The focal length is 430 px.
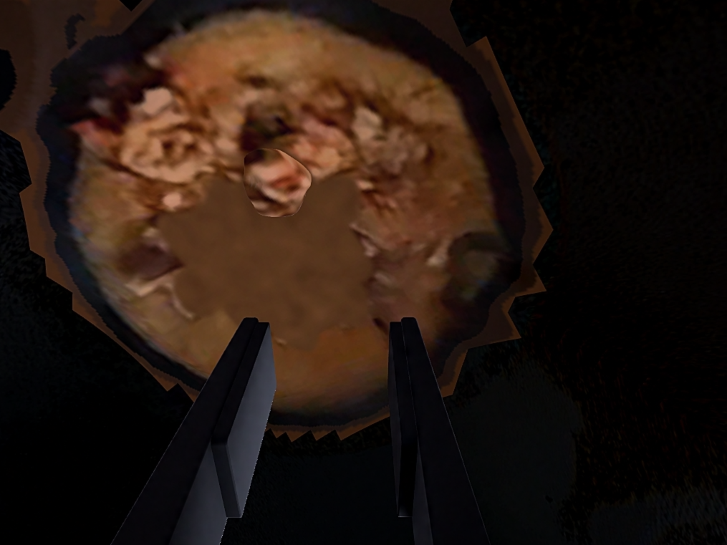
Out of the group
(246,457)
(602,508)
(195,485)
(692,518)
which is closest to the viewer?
(195,485)

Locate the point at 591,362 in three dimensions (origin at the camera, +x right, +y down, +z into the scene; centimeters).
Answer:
(10.1, 4.0, 19.0)

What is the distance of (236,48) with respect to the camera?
163mm

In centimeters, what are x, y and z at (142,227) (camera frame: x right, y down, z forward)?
(-10.7, -2.2, 20.9)

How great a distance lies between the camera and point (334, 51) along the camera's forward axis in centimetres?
16.1

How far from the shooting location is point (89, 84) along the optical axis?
0.17 m

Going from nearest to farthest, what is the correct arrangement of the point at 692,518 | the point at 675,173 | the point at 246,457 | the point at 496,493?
the point at 246,457 < the point at 675,173 < the point at 692,518 < the point at 496,493

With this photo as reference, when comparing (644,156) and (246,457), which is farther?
(644,156)

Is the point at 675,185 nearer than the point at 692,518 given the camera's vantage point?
Yes

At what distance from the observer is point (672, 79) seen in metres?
0.12

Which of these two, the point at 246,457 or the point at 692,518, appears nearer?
the point at 246,457

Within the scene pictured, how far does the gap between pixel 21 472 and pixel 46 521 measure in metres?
0.03

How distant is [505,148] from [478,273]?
0.201 ft

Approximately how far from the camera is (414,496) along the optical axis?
85 mm

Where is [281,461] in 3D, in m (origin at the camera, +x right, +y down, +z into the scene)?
(-0.049, 0.112, 0.256)

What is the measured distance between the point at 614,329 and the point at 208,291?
0.19 metres

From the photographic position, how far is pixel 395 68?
0.16 metres

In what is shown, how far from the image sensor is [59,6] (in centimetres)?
14.6

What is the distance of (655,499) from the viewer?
180mm

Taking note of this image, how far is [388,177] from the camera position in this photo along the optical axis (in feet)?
0.61

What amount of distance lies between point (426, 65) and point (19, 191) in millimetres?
178

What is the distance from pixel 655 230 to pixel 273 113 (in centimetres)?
15.2

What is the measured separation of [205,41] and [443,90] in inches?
3.57
